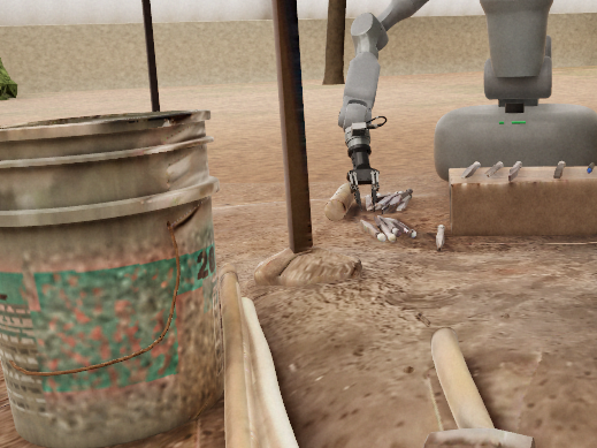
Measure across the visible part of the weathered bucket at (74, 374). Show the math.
True span ≈ 39.8 cm
Opposite edges: (106, 114), (114, 445)
Apparent span = √((114 − 106)² + (445 − 114)²) = 331 px
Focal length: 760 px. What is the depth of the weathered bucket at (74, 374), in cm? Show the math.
Depth = focal length × true span ÷ apparent span = 760 × 39.8 ÷ 331 = 91.4 cm
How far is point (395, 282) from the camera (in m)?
1.49
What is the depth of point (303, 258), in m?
1.48
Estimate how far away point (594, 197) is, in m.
1.91
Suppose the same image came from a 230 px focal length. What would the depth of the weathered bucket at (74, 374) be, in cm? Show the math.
Depth = focal length × true span ÷ apparent span = 230 × 39.8 ÷ 331 = 27.7 cm
